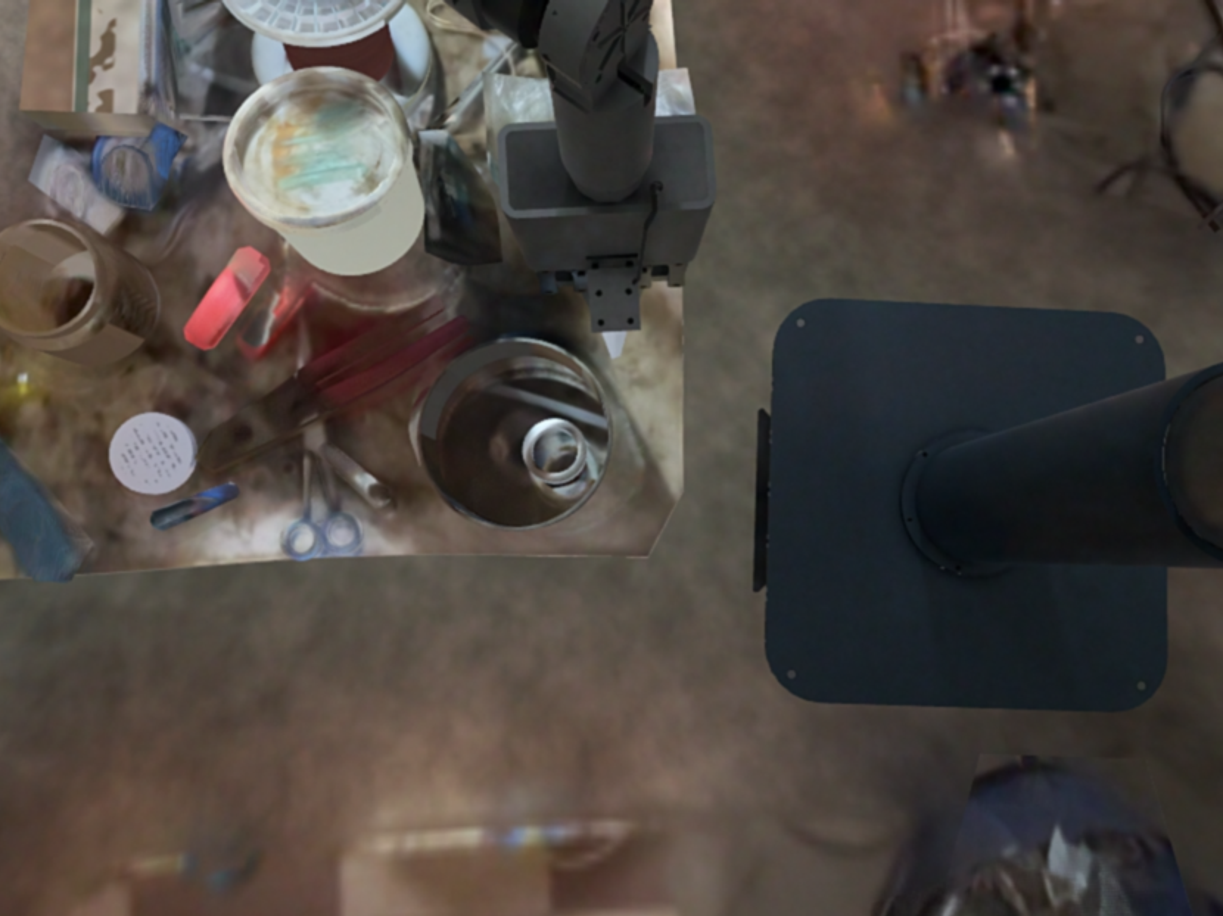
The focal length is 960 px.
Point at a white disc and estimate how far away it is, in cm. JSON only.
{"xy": [152, 448], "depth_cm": 67.0}
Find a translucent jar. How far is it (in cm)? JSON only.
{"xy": [64, 279], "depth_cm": 68.1}
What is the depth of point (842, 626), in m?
1.232
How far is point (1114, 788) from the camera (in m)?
1.348
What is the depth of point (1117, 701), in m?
1.240
